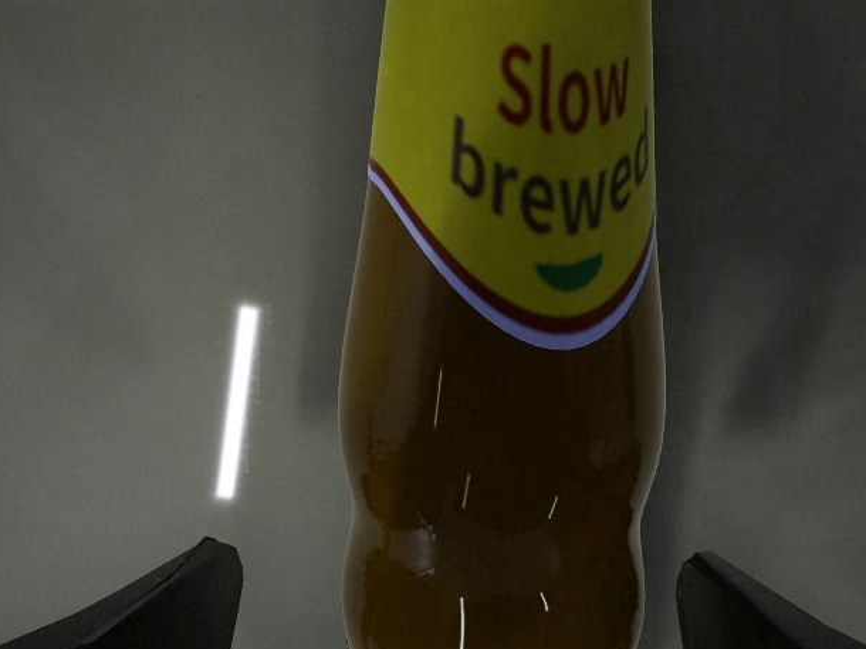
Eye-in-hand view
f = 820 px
Prompt: Please find the distance between pixel (581, 57) and the gripper's fingertips. [inches] Digits only.
Response: 3

Prompt: Hey, is the hand aimed at pixel (642, 125) to within about 1.3 inches?
Response: No

Prompt: Pixel (619, 68) left of the gripper?
Response: No

